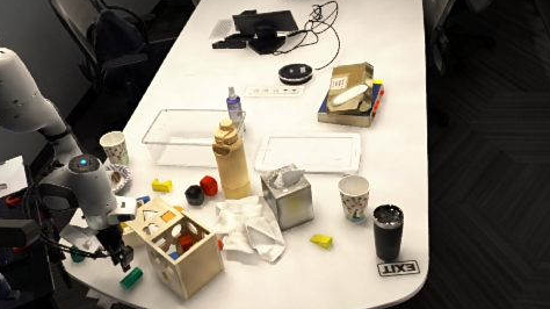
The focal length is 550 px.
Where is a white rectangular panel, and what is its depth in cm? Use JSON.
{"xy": [319, 162], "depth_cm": 178.2}
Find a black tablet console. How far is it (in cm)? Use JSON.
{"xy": [258, 22], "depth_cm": 244.0}
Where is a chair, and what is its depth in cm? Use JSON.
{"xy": [436, 64], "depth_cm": 265.3}
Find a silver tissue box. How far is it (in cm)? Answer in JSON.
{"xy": [296, 200], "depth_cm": 152.9}
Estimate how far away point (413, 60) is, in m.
2.202
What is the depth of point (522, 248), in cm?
222.7
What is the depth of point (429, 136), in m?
2.895
